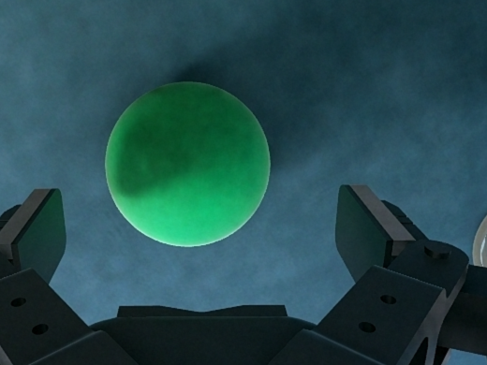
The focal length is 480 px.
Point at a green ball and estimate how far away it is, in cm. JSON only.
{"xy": [169, 153], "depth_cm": 15.7}
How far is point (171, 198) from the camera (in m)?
0.159
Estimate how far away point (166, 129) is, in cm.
16.0
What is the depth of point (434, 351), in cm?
8.7
